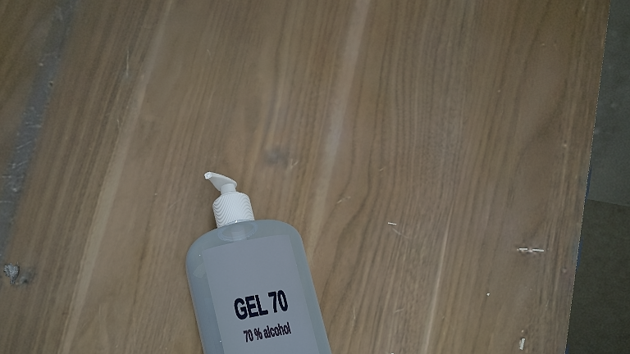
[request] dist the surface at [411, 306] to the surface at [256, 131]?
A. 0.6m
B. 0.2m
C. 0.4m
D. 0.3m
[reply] B
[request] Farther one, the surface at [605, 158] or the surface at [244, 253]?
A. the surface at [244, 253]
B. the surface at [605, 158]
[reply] B
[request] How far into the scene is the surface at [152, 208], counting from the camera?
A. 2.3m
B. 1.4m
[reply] B
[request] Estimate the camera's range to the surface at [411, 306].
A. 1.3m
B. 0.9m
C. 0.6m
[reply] A
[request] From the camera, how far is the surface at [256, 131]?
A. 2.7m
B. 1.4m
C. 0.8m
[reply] B
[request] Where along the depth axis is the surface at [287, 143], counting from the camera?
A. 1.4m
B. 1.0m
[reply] A
